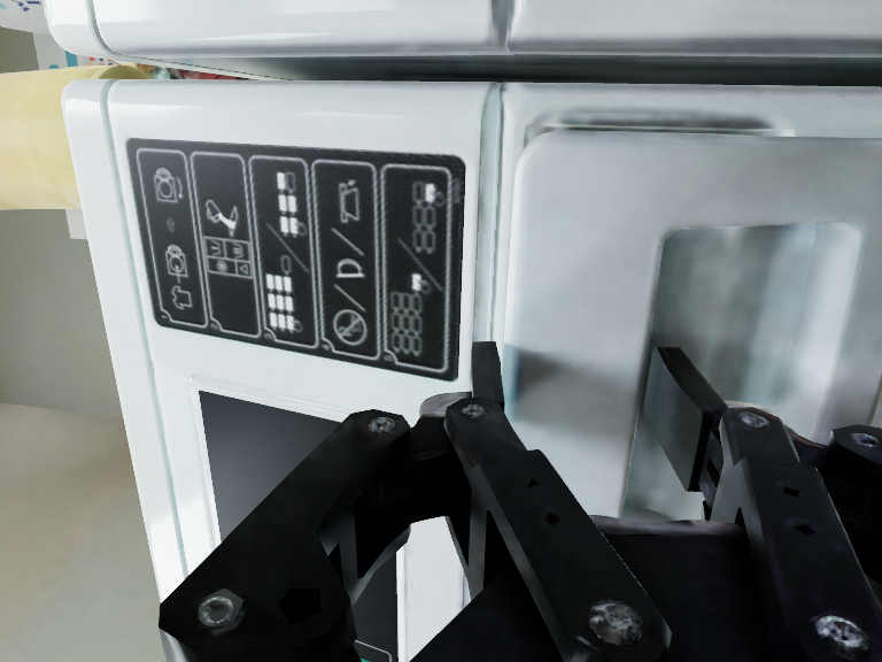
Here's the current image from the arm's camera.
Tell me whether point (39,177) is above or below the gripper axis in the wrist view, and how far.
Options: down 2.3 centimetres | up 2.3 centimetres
up 2.3 centimetres
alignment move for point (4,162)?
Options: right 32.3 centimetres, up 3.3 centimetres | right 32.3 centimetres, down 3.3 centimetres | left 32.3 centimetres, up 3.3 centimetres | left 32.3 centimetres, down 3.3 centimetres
left 32.3 centimetres, up 3.3 centimetres
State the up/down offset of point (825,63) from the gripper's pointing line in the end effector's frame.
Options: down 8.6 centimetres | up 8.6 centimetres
up 8.6 centimetres
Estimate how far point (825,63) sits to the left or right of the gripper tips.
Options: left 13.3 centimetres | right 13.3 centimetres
right 13.3 centimetres
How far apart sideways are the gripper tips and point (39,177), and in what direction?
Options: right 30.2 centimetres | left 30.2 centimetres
left 30.2 centimetres
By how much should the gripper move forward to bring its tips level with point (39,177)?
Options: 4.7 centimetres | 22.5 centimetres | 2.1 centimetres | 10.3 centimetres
22.5 centimetres
